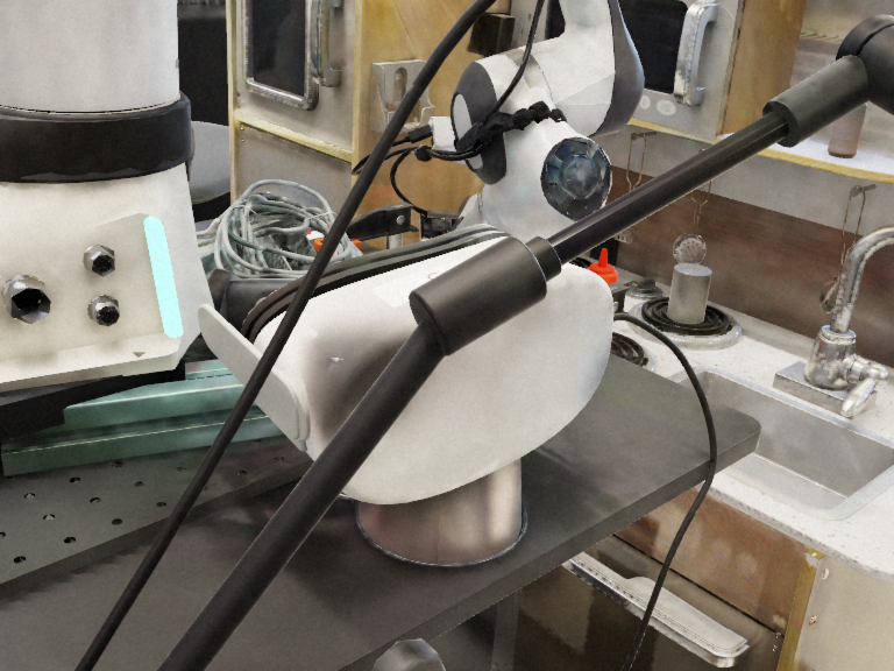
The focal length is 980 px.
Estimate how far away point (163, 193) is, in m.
0.564
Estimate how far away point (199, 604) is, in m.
0.474
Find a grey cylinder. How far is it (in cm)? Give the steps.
Pixel: (685, 289)
Endpoints: (684, 323), (694, 263)
Size in pixels = sqrt((694 - 684)^2 + (323 - 263)^2) = 61 px
Actual size ≈ 7.3 cm
Distance = focal length * actual size / size in pixels = 980 * 7.3 / 61 = 117.3 cm
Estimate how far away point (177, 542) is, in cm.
51.7
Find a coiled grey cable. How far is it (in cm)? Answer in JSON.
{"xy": [243, 210], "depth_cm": 81.2}
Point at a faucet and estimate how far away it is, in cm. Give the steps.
Pixel: (855, 256)
Endpoints: (830, 329), (882, 225)
Size in pixels = sqrt((882 - 830)^2 + (329 - 225)^2) = 116 px
Actual size ≈ 11.5 cm
Distance = focal length * actual size / size in pixels = 980 * 11.5 / 116 = 97.2 cm
